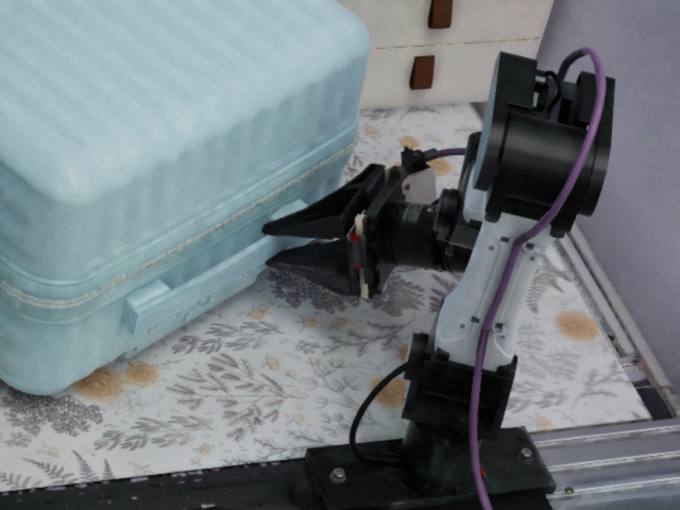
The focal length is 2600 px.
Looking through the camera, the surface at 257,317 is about two hundred thirty-two centimetres away.
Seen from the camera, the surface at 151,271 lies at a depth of two hundred seventeen centimetres.
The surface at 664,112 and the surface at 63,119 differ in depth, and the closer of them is the surface at 63,119.
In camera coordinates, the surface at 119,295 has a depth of two hundred fifteen centimetres.
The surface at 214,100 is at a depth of two hundred fourteen centimetres.
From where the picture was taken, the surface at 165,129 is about two hundred ten centimetres away.
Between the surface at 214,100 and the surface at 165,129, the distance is six centimetres.
